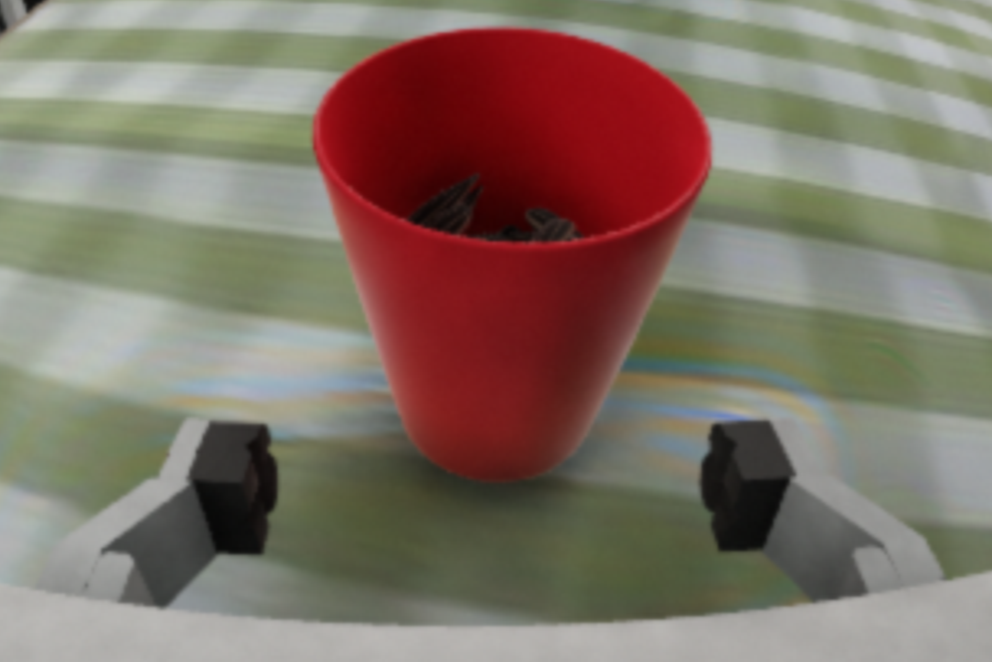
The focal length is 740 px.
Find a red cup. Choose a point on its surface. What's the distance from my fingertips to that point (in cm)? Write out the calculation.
Where the fingertips would meet: at (491, 448), depth: about 12.9 cm
Red cup: at (523, 112), depth: about 15.3 cm
Forward = object depth - fingertip depth = 15.3 - 12.9 = 2.4 cm
Right of the fingertips: about 0.8 cm
Down from the fingertips: about -6.6 cm
Straight-line distance = sqrt(forward^2 + right^2 + down^2) = sqrt(2.4^2 + 0.8^2 + (-6.6)^2) = 7.1 cm
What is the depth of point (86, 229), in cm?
22.4
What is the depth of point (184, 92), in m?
0.283
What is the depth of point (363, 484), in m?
0.164
